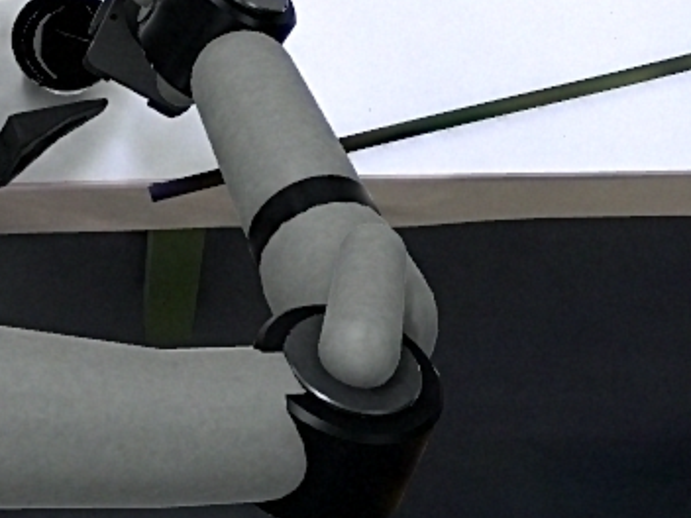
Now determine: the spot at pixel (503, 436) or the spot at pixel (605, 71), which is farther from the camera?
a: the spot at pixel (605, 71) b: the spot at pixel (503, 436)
b

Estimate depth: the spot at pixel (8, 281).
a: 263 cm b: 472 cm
a

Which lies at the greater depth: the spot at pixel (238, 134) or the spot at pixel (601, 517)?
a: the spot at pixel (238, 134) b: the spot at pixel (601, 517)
b

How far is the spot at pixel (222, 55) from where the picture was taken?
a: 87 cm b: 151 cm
b

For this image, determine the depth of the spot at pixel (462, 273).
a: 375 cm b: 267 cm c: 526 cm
b

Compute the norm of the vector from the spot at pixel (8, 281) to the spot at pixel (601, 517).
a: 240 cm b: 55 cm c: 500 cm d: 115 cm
b

